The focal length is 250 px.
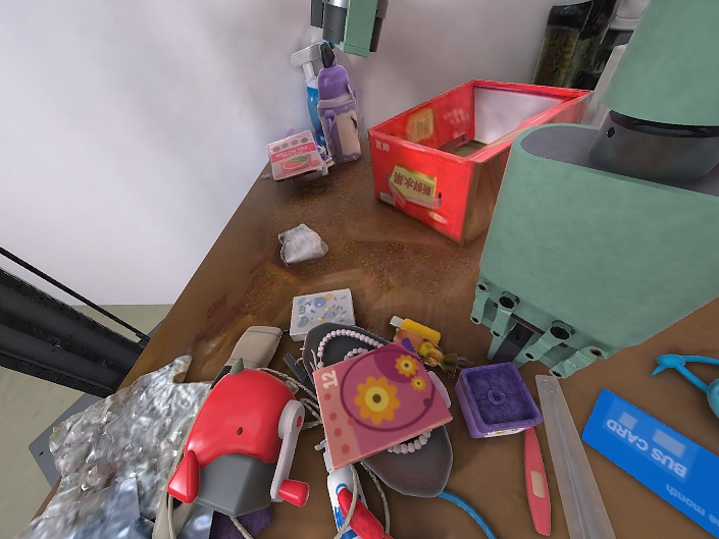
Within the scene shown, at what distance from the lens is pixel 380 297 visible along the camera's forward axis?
13.27 inches

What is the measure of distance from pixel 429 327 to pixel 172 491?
259mm

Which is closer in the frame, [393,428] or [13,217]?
[393,428]

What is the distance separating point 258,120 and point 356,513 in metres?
0.78

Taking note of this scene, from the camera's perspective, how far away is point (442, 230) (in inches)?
15.28

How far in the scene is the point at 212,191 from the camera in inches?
32.59

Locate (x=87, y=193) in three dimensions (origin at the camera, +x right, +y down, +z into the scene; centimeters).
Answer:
(-96.3, -26.8, 86.8)

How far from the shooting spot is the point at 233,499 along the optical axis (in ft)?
0.54

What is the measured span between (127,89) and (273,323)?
2.475 ft

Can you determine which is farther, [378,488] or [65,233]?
[65,233]

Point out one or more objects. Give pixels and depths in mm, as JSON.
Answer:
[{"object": "translucent flat strip", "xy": [587, 501], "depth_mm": 189}, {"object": "pink flowered square", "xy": [376, 387], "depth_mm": 196}, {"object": "red crank pencil sharpener", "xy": [260, 414], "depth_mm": 192}]

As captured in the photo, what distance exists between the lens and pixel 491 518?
0.19m

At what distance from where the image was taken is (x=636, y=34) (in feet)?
0.28

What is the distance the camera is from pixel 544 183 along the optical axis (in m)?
0.12

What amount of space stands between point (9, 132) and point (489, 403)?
135.0 cm

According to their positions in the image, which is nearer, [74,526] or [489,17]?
[74,526]

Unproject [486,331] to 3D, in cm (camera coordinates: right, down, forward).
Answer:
(14.1, 7.0, 28.8)

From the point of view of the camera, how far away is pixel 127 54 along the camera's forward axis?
1.848 feet
